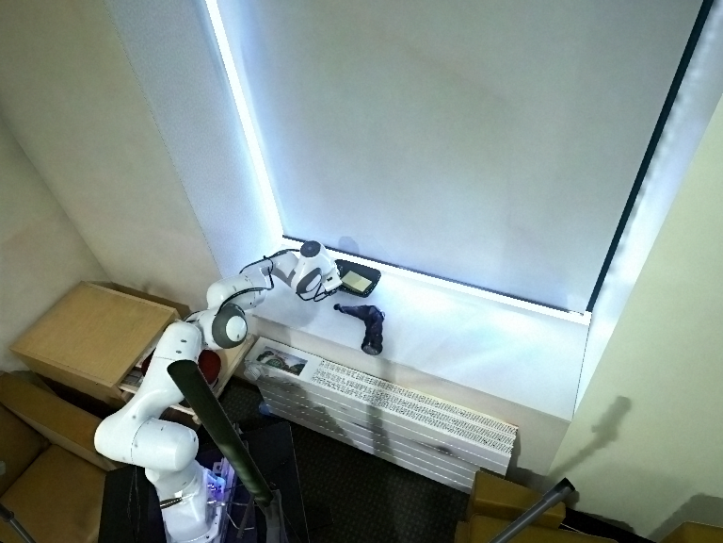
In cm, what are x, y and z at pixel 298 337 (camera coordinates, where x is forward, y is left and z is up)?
(192.4, 24.8, -25.9)

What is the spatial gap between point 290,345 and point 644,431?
4.185 ft

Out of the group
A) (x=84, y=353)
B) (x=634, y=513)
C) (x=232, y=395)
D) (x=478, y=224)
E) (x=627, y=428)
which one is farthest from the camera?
(x=232, y=395)

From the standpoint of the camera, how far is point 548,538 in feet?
5.226

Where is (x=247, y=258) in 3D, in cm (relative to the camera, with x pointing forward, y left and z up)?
(197.7, 46.6, 5.2)

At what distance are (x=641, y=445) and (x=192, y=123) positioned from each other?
1692mm

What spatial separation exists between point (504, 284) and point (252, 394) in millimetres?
1473

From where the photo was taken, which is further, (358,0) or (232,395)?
(232,395)

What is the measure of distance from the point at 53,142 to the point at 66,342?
2.594ft

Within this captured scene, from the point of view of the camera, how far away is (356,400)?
1807 mm

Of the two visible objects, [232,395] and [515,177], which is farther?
[232,395]

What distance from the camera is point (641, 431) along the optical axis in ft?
4.643

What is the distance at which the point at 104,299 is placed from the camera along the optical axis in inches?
83.30

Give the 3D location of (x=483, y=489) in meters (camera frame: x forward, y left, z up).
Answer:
(1.640, -0.412, -0.736)

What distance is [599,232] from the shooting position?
146.7 centimetres

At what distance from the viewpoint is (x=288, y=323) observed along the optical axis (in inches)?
73.64

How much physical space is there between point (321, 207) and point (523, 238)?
2.567 feet

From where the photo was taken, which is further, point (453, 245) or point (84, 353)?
point (84, 353)

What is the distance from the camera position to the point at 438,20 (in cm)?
123.8

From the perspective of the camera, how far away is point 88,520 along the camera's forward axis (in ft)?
5.724

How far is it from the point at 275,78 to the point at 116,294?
120.5 cm

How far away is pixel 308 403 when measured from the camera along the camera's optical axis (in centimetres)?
202.2

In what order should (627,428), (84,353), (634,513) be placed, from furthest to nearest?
(84,353), (634,513), (627,428)
